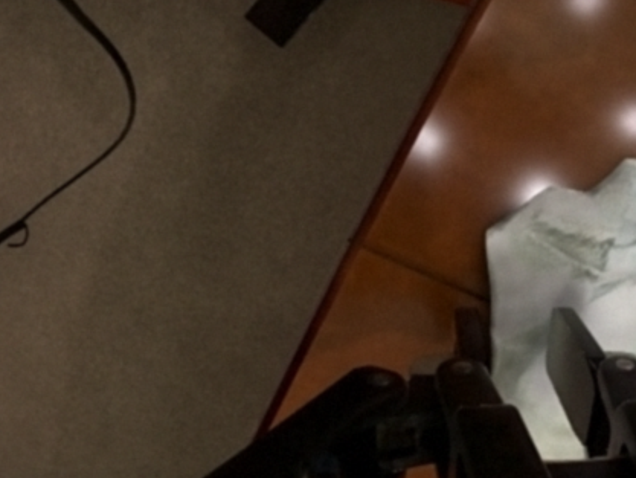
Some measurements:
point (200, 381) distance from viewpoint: 1.080m
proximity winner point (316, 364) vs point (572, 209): point (572, 209)
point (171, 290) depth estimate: 1.032m
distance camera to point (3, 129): 0.975m
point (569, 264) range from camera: 0.162m
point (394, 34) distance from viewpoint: 0.874m
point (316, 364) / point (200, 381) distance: 0.957m
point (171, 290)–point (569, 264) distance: 0.944m
